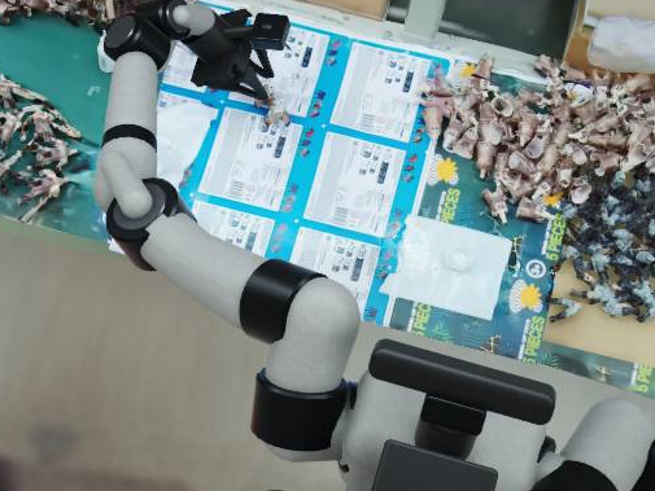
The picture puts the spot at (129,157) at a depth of 203 cm.
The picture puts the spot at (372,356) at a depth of 172 cm.
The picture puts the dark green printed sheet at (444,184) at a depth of 237 cm.
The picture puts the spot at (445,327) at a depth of 228 cm.
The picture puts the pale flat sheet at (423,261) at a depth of 232 cm.
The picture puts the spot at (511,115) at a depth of 238 cm.
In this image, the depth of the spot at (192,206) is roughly 234 cm.
